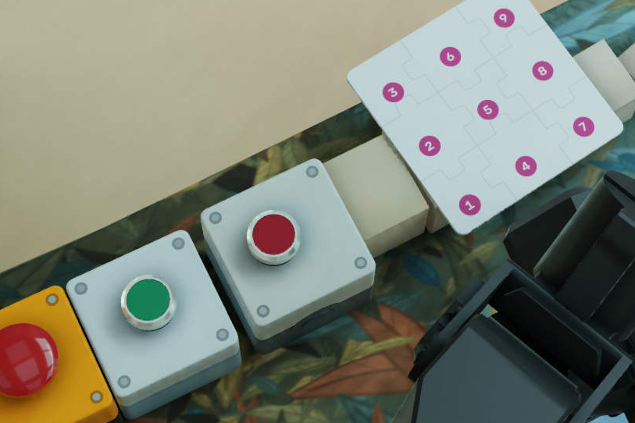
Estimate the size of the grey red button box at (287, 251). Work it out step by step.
Actual size ≈ 9.3 cm
Endpoints: (255, 185), (324, 325)
Size in pixels = √((324 - 255)² + (325 - 185)²) = 156 px
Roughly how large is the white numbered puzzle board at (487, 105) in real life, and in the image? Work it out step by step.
Actual size ≈ 11.9 cm
Endpoints: (428, 23), (543, 184)
Size in pixels = √((543 - 428)² + (184 - 23)²) = 198 px
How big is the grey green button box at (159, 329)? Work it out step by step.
Actual size ≈ 8.9 cm
Endpoints: (125, 254), (188, 392)
Size in pixels = √((188 - 125)² + (392 - 254)²) = 152 px
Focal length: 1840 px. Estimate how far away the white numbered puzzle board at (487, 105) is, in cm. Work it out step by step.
Depth = focal length × actual size / size in pixels = 1840 × 11.9 / 198 = 110.6 cm
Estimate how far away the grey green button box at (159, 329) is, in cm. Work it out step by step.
Depth = focal length × actual size / size in pixels = 1840 × 8.9 / 152 = 107.7 cm
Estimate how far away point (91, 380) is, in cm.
98.0
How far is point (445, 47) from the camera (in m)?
1.082
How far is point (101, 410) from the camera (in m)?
0.976
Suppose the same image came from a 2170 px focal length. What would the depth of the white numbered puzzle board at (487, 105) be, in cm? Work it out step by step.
Depth = focal length × actual size / size in pixels = 2170 × 11.9 / 198 = 130.4 cm
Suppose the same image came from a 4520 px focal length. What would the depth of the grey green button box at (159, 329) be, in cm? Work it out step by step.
Depth = focal length × actual size / size in pixels = 4520 × 8.9 / 152 = 264.7 cm
